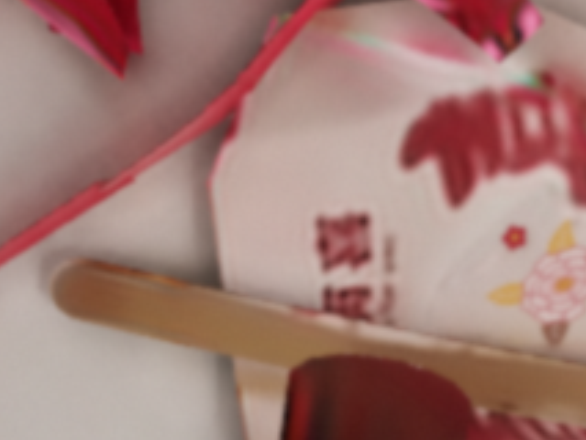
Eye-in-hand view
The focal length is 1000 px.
> How far is the white printed card near (x=375, y=155) from me, looking through this camera? Tell me briefly.
Depth: 20.9 cm.
> Find the real distance, not the image one, between the surface at (x=554, y=427) and the white printed card near (x=375, y=155). Tell me briefly.
~7.4 cm
> does the camera sit more than 37 cm from the surface at (x=562, y=397)
Reply YES or NO.
NO
> Let me know the depth of the surface at (x=259, y=196). Tell me briefly.
21.6 cm or so.
> Estimate the camera's range to the surface at (x=460, y=298). Tell me briefly.
Depth: 21.4 cm.
> What's the depth of the surface at (x=554, y=427) in this frame? Tell me briefly.
Approximately 22.1 cm.
